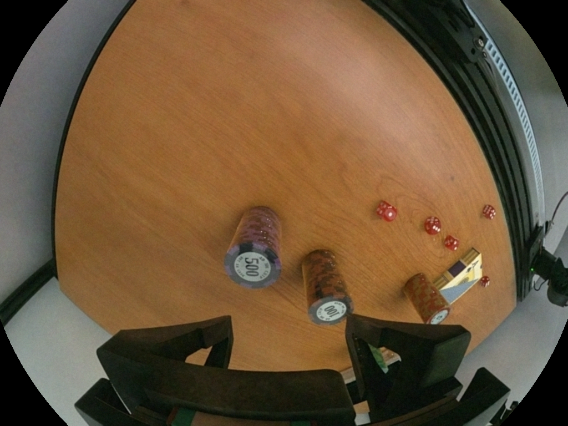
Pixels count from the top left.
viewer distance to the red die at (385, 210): 0.18 m.
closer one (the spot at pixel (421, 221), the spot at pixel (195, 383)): The spot at pixel (195, 383).
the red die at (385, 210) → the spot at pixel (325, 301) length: 0.10 m.
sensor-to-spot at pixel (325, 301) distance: 0.15 m.
